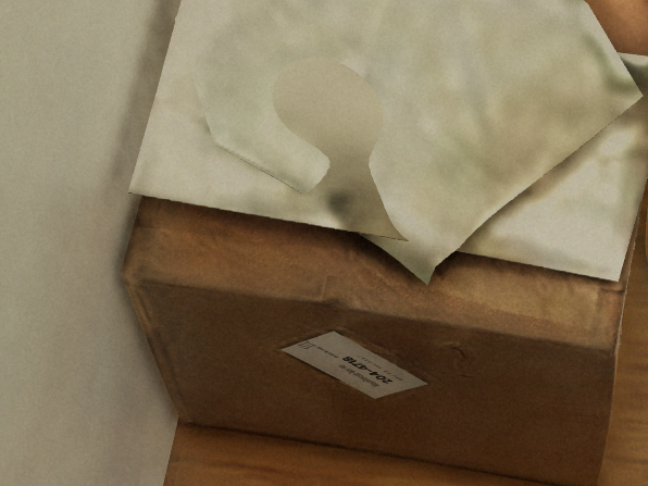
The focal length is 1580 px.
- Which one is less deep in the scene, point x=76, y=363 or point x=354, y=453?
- Point x=76, y=363
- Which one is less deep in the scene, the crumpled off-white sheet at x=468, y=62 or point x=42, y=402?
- Point x=42, y=402
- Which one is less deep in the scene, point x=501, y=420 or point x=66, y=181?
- Point x=66, y=181
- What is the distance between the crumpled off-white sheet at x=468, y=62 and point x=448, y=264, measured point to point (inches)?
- About 3.8 inches
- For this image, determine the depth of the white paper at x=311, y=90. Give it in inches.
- About 27.9 inches
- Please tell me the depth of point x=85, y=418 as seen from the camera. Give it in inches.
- About 26.7 inches
